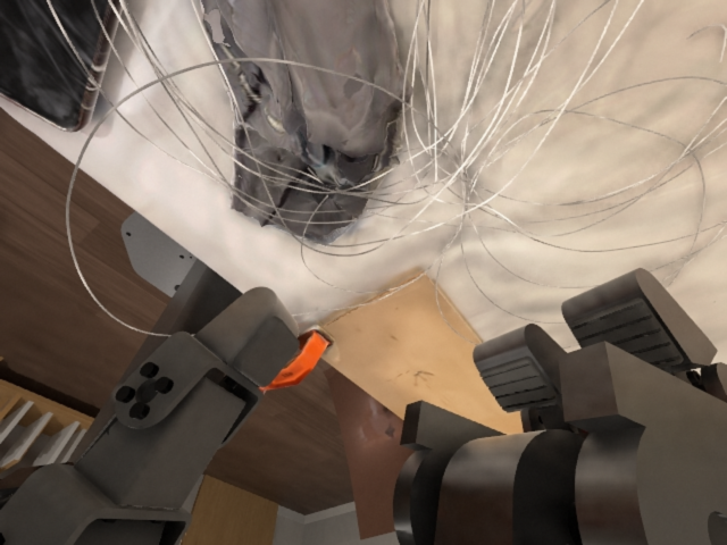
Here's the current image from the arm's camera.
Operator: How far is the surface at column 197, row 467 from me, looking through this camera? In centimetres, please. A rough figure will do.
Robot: 10 centimeters
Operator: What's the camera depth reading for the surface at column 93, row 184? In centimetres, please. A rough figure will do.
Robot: 128 centimeters
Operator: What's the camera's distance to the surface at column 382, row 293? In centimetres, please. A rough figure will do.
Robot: 31 centimeters
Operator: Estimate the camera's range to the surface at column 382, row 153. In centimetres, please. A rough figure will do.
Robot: 21 centimeters
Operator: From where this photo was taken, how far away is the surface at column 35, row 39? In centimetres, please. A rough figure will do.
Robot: 18 centimeters
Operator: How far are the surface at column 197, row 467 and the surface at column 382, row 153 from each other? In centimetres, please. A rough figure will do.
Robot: 18 centimeters
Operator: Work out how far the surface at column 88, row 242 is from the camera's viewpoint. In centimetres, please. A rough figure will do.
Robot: 143 centimeters
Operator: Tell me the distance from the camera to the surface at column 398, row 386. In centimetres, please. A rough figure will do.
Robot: 40 centimeters
